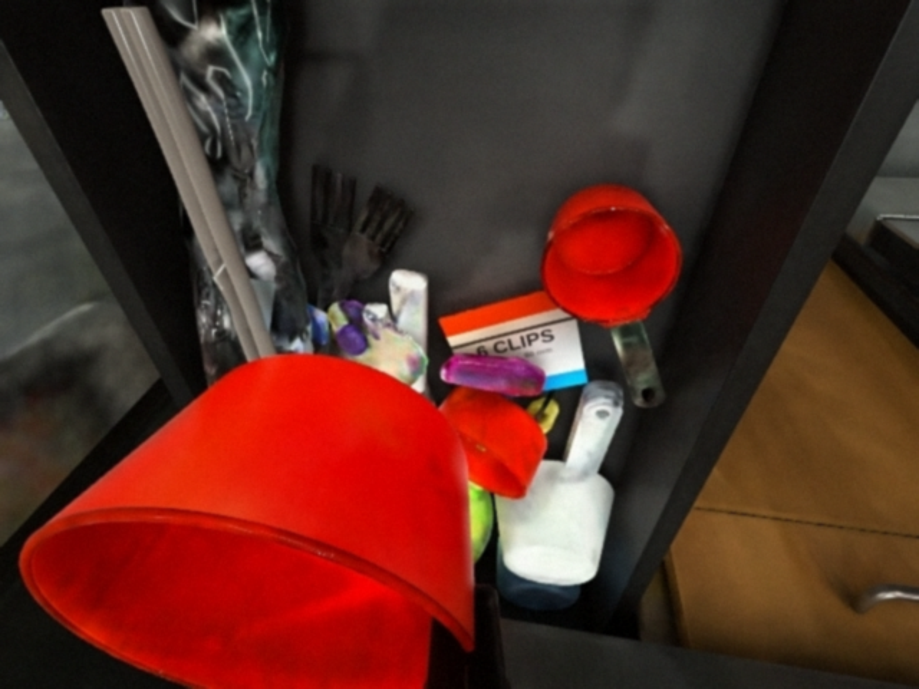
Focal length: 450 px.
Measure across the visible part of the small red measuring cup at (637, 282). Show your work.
Real size ≈ 4.9 cm
Endpoints: (590, 321), (680, 247)
Size in the image = √((680 - 590)² + (321 - 247)²) = 117 px
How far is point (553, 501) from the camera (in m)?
0.300
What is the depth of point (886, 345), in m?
0.553
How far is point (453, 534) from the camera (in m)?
0.092
